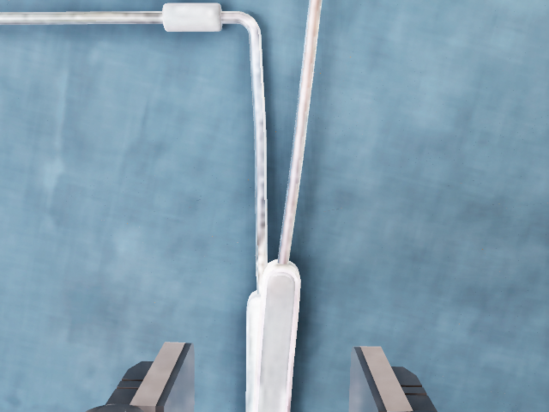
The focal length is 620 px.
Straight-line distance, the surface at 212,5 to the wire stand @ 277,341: 11 centimeters.
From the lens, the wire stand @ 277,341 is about 21 centimeters away.
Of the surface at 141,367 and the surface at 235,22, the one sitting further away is the surface at 235,22.
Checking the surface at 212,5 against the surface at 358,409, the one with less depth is the surface at 358,409.
